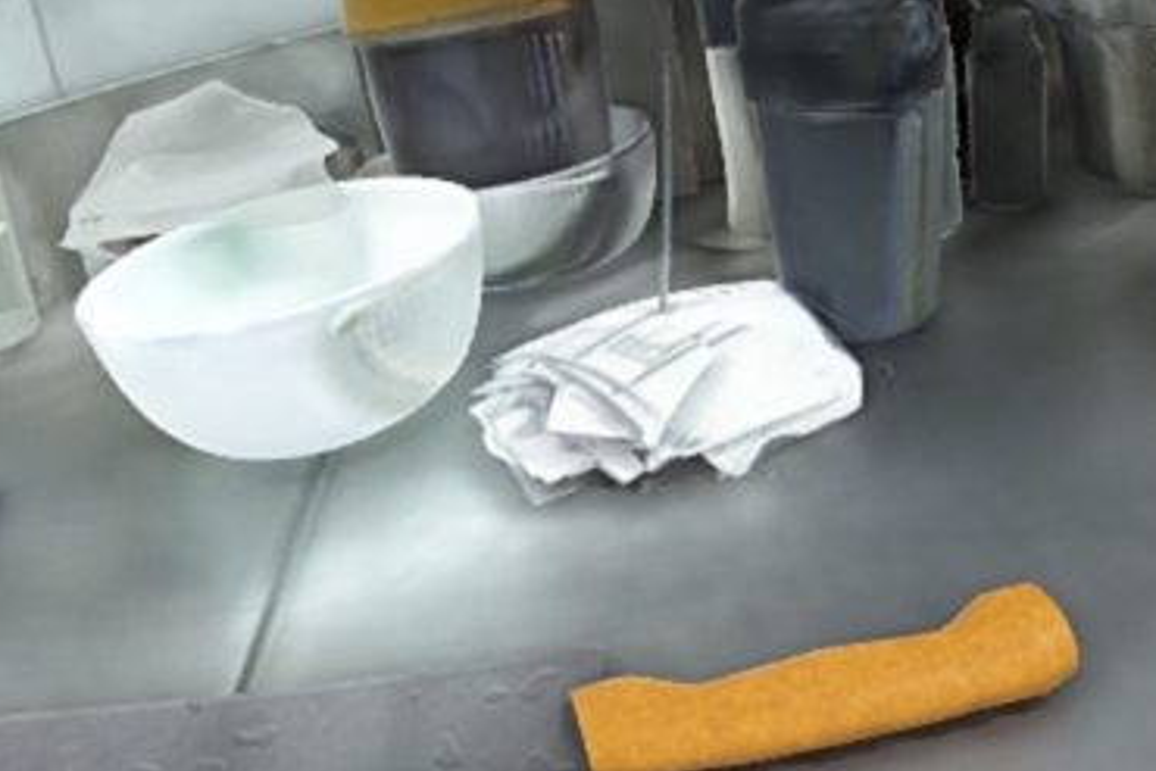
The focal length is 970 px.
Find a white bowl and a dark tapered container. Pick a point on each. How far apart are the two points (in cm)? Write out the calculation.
White bowl: at (176, 335), depth ~ 34.3 cm
Dark tapered container: at (857, 142), depth ~ 34.9 cm
Difference across the image ~ 26.7 cm
Depth difference = 34.9 - 34.3 = 0.6 cm
Total distance = sqrt(difference across the image**2 + depth difference**2) = sqrt(26.7**2 + 0.6**2) = 26.7 cm
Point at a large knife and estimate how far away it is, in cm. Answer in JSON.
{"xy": [504, 703], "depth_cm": 23.8}
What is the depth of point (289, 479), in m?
0.394
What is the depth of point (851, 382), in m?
0.347
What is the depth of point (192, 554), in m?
0.355
